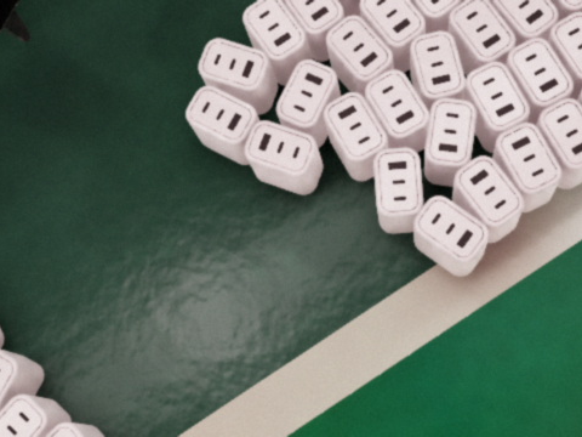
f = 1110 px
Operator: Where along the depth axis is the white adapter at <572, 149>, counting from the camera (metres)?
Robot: 0.684 meters
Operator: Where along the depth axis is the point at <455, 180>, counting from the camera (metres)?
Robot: 0.688 meters
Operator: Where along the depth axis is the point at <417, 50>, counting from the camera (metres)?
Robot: 0.709 meters
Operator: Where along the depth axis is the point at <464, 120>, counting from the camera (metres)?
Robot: 0.695 meters
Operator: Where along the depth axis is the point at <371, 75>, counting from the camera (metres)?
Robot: 0.708 meters
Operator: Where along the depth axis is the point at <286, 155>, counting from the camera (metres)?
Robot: 0.703 meters
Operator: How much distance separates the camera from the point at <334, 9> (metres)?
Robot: 0.722 meters
